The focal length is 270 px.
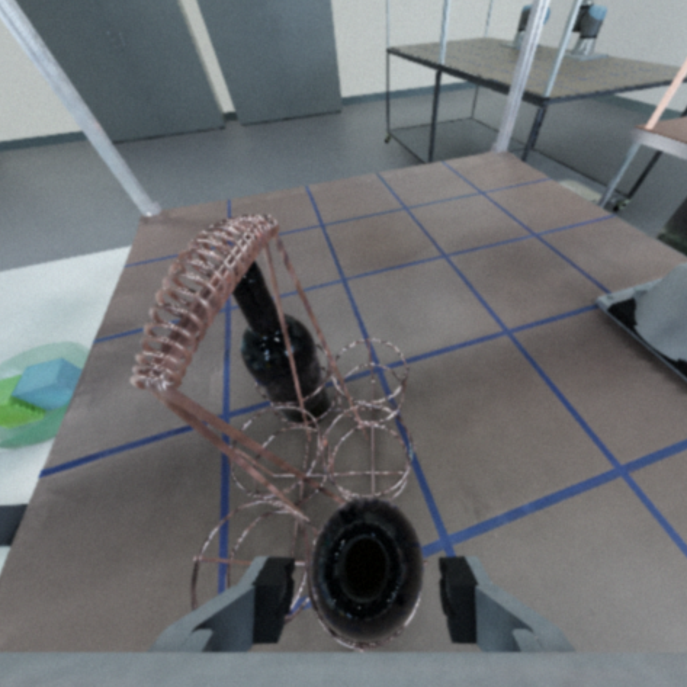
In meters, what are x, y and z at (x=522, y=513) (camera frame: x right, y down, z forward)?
(0.216, 0.195, 0.290)

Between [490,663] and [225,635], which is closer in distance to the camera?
[490,663]

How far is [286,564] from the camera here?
0.349 feet

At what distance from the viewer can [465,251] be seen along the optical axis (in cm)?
58.8

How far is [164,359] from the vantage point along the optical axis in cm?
8.6

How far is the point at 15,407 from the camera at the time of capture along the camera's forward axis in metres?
0.549

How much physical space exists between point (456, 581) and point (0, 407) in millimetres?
739

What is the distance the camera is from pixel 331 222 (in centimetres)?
73.6

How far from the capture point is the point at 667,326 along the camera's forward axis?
0.331 meters

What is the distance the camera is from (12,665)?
70 millimetres

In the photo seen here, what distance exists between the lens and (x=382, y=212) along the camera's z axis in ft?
2.419

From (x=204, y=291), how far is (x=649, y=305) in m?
0.598

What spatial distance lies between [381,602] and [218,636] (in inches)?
1.92

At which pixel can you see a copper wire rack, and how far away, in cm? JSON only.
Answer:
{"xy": [176, 401], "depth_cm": 9.0}

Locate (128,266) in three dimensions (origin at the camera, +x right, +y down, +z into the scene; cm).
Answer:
(-48.2, -18.8, 72.3)

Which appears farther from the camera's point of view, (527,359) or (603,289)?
(603,289)

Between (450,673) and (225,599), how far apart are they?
7.0 cm

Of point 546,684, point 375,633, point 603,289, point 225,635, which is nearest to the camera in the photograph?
point 546,684

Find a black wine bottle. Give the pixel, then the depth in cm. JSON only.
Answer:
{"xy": [368, 577], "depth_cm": 27.4}
